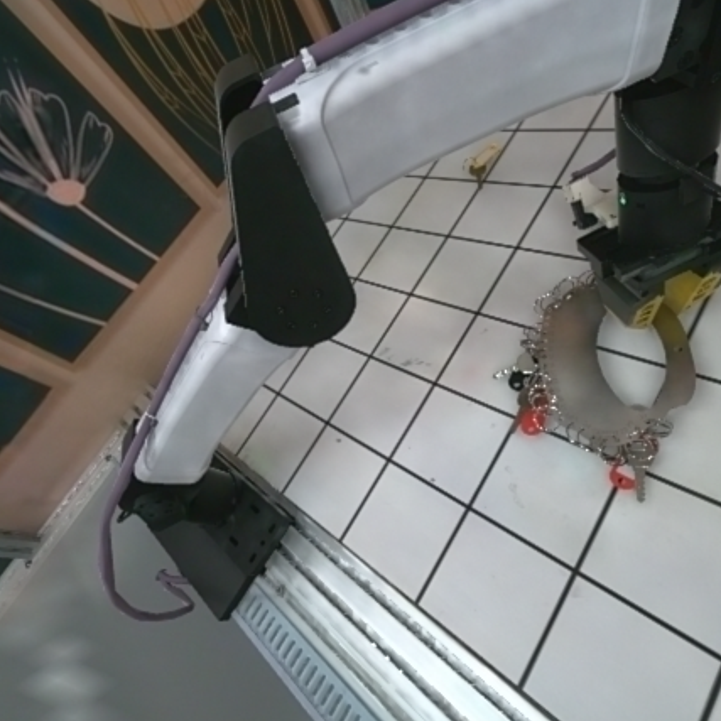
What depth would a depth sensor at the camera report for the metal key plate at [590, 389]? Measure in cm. 34.7
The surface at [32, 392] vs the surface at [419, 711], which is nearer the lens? surface at [419, 711]
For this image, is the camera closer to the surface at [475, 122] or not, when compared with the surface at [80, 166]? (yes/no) Yes
